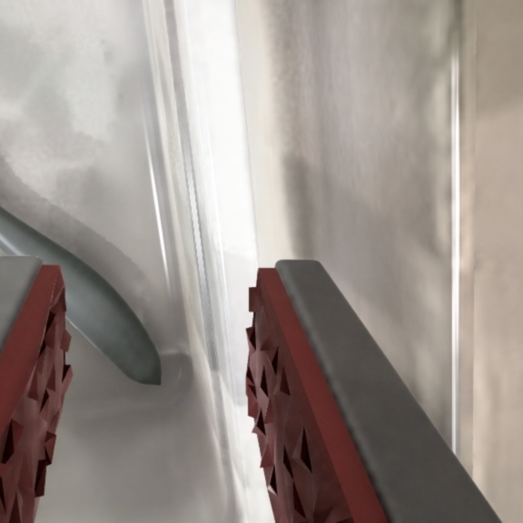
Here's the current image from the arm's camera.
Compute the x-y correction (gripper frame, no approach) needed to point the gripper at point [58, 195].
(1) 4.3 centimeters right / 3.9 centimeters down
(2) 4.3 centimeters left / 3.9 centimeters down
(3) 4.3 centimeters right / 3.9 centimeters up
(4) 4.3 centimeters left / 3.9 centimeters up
(2)
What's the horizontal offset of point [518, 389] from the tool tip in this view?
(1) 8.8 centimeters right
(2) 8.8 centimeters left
(1)
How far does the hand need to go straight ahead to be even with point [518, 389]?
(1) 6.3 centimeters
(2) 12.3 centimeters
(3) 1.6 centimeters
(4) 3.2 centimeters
(1)
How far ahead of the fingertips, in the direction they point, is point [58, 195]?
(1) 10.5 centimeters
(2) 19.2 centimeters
(2)
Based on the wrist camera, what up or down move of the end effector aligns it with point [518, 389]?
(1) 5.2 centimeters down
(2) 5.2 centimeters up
(1)
